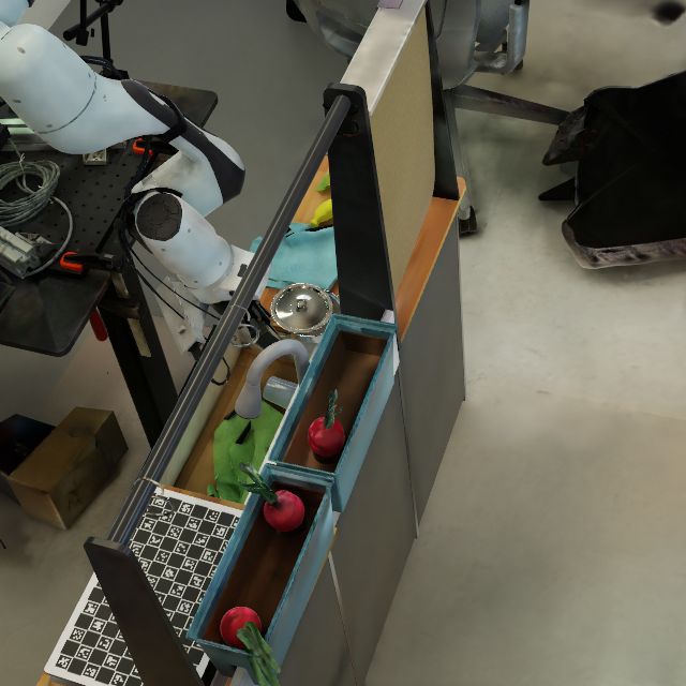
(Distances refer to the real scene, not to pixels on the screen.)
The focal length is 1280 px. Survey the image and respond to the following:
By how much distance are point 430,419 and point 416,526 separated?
0.214 m

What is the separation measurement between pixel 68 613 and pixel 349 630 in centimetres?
62.9

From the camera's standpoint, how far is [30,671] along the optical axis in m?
2.328

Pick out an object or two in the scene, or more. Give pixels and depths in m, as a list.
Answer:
- silver pot lid (298, 311): 2.008 m
- gray faucet (244, 404): 1.754 m
- brown cardboard box (92, 440): 2.488 m
- red radish (277, 511): 1.622 m

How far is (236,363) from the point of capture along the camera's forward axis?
2.101m

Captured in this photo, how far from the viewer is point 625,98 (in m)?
2.829

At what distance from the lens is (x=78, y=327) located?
1900mm

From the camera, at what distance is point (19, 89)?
1553 millimetres

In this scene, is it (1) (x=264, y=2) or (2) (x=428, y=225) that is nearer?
(2) (x=428, y=225)

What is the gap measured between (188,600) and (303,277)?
2.006ft

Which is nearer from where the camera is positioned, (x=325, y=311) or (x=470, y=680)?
(x=325, y=311)

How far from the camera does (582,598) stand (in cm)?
230.9

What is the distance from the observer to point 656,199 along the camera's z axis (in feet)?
8.911

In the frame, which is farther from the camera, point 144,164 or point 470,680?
point 470,680

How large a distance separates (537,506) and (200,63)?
63.78 inches

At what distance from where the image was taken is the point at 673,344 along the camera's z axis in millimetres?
2655

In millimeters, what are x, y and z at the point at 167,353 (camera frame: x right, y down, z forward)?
(-382, 22, 2779)

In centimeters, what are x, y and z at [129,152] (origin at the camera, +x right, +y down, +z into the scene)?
(-35.5, -31.6, 211.9)
